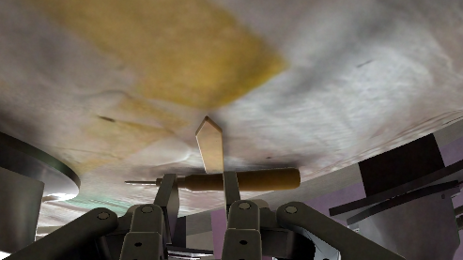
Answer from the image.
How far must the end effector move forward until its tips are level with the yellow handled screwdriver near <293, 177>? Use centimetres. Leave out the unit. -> 4.2
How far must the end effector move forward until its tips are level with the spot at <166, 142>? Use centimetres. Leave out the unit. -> 1.6
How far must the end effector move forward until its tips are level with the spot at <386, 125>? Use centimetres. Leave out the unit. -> 1.6
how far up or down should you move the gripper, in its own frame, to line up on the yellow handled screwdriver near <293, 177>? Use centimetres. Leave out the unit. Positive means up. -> -1.5
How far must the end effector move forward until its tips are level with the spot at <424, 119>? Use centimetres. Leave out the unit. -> 1.1
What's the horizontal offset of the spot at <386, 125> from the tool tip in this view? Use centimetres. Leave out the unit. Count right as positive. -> +12.0
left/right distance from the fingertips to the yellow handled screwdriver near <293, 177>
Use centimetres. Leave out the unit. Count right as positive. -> +6.5
